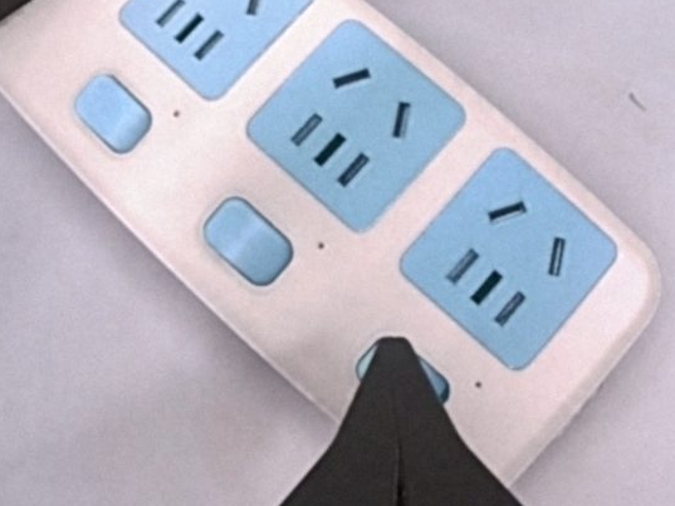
**what depth is point (429, 72) at
Use a full sentence.**
The distance between the lens and point (429, 72) is 5.1in.

**what depth is the white power strip at pixel (270, 171) at
Use a full sentence.**
The distance between the lens and the white power strip at pixel (270, 171) is 5.2in.

**what depth is point (303, 181) at
Use a full sentence.**
The distance between the lens and point (303, 181) is 5.2in.

**what depth is point (309, 391) at
Use a full sentence.**
The distance between the lens and point (309, 391) is 5.1in.

**what depth is point (352, 113) at
Use a full sentence.**
The distance between the lens and point (352, 113) is 5.2in.

**what depth is point (205, 195) at
Use a full sentence.**
The distance between the lens and point (205, 195) is 5.2in.

**Point (205, 195) is how far from the white power strip at pixel (270, 171)? Reply in plain English.**
Straight-line distance, the white power strip at pixel (270, 171) to point (205, 195): 0.6in.

